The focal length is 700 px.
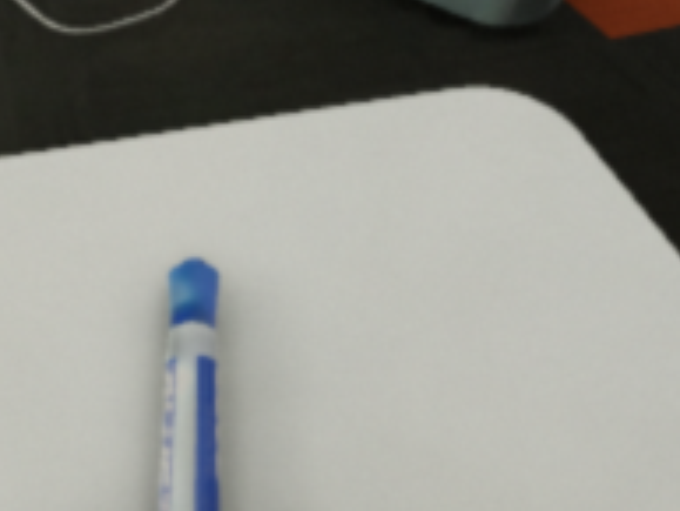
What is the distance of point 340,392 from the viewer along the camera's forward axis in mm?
242

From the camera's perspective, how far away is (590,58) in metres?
1.474

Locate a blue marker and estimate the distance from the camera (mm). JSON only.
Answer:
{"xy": [195, 491], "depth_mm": 197}

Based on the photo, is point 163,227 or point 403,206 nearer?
point 163,227

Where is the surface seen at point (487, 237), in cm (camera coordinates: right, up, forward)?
(5.6, 0.8, 29.4)

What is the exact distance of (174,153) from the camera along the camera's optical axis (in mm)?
298

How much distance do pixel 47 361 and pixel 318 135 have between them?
155 mm

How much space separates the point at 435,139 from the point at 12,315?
19.7cm

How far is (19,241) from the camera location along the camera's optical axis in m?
0.257

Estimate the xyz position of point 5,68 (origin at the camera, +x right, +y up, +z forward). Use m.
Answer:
(-0.647, 0.359, 1.231)

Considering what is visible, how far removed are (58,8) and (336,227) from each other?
4.395 ft

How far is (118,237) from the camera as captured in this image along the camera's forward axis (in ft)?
0.872

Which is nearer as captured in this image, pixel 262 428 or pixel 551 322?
pixel 262 428

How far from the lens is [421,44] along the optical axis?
143.9cm

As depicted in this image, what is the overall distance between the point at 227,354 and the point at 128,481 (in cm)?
5.3

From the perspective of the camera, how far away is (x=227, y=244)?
0.272 metres

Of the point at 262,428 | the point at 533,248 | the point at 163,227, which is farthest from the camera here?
the point at 533,248

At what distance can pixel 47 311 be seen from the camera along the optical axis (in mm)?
241
